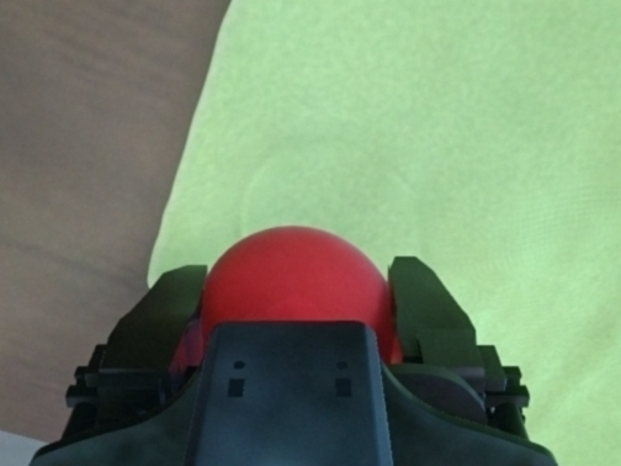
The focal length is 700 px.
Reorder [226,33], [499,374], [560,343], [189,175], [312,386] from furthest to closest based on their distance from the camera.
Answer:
[560,343] > [189,175] > [226,33] > [499,374] > [312,386]

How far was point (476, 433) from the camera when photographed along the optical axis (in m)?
0.130

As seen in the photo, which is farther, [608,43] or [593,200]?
[593,200]

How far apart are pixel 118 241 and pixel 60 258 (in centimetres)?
2.1

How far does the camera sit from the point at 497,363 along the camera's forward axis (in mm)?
152

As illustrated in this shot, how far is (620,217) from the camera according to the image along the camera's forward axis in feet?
0.727

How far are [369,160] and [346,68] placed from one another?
2.9 cm

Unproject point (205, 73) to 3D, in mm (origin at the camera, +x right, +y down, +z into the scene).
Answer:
(-30, -45, 199)

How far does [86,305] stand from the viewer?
23.8 cm

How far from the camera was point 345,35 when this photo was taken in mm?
193

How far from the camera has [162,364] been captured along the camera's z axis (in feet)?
0.469

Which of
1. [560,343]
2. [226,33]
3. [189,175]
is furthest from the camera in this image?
[560,343]

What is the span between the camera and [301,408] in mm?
101

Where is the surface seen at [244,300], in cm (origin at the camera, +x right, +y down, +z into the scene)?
(-1.5, 1.5, 16.2)

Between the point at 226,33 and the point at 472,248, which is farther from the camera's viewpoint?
the point at 472,248

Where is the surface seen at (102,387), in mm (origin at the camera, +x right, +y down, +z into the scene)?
(-42, 31, 141)

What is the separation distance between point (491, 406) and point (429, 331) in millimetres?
20

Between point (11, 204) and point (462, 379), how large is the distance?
15.2cm

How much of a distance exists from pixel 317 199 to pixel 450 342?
8.1 cm

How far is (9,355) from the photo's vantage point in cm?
24.9

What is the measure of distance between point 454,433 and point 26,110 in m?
0.151

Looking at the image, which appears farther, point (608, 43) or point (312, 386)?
point (608, 43)

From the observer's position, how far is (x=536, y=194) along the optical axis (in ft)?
0.711
